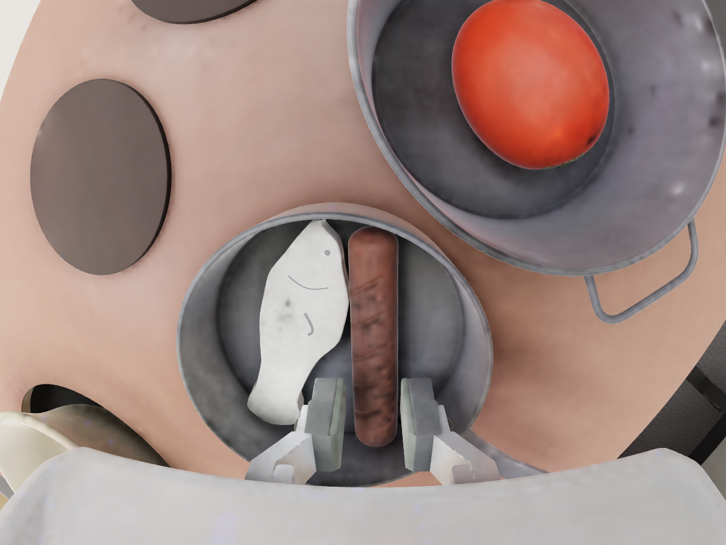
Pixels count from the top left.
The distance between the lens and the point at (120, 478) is 80 millimeters.
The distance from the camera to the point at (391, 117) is 139 millimeters.
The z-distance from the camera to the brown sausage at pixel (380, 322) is 145 millimeters.
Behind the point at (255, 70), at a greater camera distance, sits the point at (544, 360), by 35 millimeters.
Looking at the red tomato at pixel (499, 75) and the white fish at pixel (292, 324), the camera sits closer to the red tomato.
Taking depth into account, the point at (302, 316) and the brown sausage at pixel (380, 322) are 32 millimeters apart.
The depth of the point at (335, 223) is 153 millimeters.
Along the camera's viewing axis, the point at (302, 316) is 152 millimeters out.
